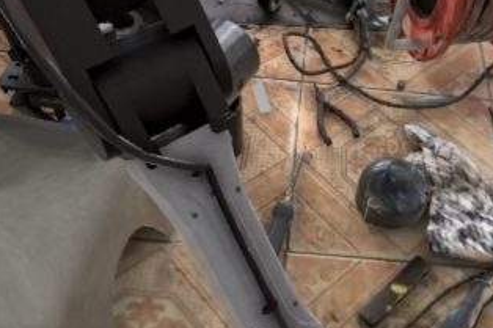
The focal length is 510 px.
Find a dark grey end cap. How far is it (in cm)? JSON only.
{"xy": [402, 184], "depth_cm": 63.5}
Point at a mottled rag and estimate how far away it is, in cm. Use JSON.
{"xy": [462, 190], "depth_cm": 67.5}
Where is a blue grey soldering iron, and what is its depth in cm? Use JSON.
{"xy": [277, 229], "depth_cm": 62.4}
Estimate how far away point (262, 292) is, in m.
0.354
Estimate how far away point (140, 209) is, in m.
0.544
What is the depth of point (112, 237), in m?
0.491
